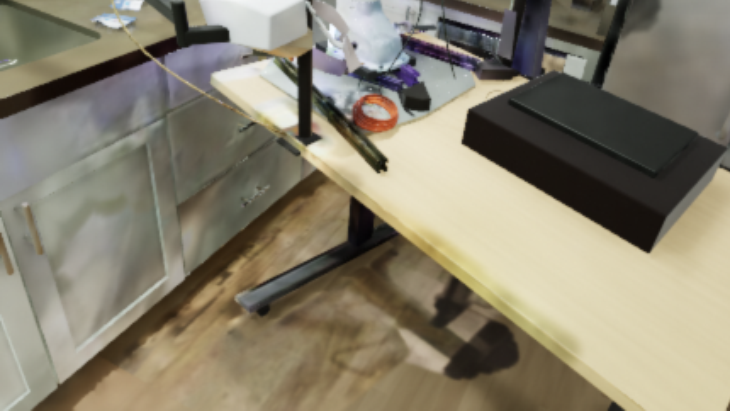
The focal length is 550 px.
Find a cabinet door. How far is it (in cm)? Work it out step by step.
Location: (80, 287)
Edges: (22, 281), (178, 229)
Span in the image = √((178 − 22)² + (281 − 229)²) = 164 px
Physical span ≈ 42.9 cm
Depth = focal length × physical span ÷ span in the image = 550 × 42.9 ÷ 164 = 143.9 cm
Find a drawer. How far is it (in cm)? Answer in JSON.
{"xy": [228, 194], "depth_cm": 177.6}
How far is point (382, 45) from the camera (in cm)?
134.5
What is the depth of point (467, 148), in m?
1.201
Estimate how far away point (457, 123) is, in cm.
128.9
